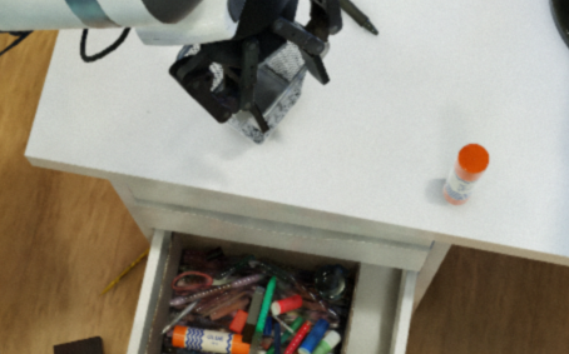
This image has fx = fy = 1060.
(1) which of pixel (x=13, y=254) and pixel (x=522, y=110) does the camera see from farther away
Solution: Pixel (x=13, y=254) is the more distant one.
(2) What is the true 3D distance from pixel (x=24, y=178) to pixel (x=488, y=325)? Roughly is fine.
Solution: I'd say 80 cm.
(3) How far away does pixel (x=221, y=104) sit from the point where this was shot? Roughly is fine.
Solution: I'd estimate 79 cm.
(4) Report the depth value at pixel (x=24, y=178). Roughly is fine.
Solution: Roughly 178 cm from the viewpoint.
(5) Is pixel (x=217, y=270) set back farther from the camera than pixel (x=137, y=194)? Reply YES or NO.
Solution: YES.
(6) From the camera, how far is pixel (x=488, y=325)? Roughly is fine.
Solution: Looks like 169 cm.
